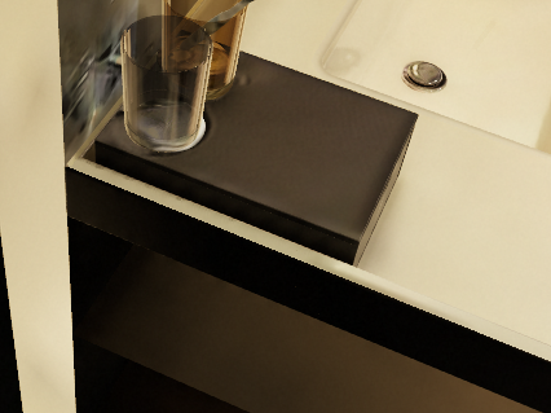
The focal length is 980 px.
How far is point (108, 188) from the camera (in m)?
0.867
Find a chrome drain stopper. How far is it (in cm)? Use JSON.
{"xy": [418, 73], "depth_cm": 136.2}
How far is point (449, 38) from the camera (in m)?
1.423
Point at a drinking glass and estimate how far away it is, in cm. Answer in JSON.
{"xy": [164, 109], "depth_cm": 81.9}
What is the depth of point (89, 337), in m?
1.074
